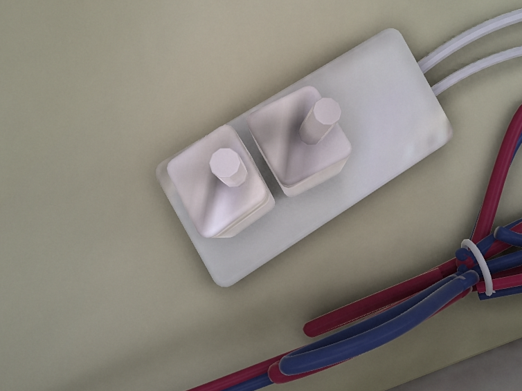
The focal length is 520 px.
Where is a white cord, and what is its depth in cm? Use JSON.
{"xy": [464, 41], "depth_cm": 22.2}
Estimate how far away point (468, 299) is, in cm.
20.7
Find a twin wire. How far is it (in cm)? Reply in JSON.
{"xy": [519, 281], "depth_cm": 17.9}
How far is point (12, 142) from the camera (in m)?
0.225
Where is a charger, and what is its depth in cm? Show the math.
Position in the image: (206, 191)
Opposite edges: (183, 204), (256, 165)
Size in the image = sqrt((256 - 183)**2 + (204 - 165)**2) = 83 px
Actual size ~ 2.3 cm
Depth = focal length * actual size / size in the image = 520 * 2.3 / 83 = 14.4 cm
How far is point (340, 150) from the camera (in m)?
0.151
